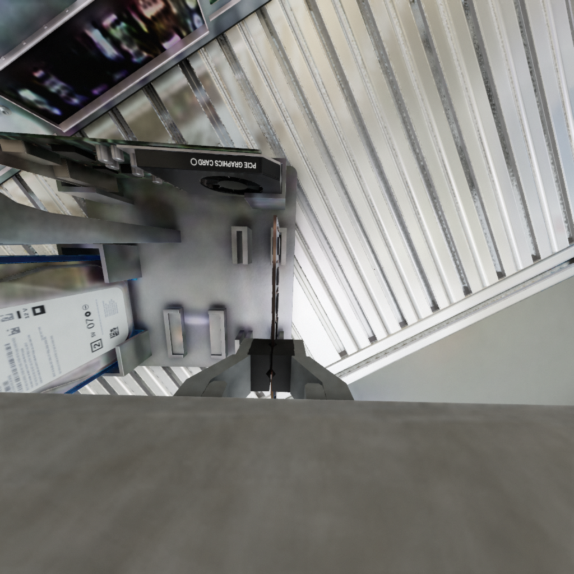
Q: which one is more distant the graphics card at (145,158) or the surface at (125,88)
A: The surface at (125,88).
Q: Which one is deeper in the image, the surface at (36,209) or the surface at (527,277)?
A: The surface at (527,277).
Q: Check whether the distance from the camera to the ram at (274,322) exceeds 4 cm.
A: Yes.
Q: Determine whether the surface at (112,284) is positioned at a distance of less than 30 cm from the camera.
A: Yes.
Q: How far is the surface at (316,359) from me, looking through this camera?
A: 21.7 cm.
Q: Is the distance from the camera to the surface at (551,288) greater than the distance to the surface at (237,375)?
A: Yes.
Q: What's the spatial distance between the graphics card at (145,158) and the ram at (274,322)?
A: 11.6 cm.
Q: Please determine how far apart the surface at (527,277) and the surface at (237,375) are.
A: 32.7 cm.
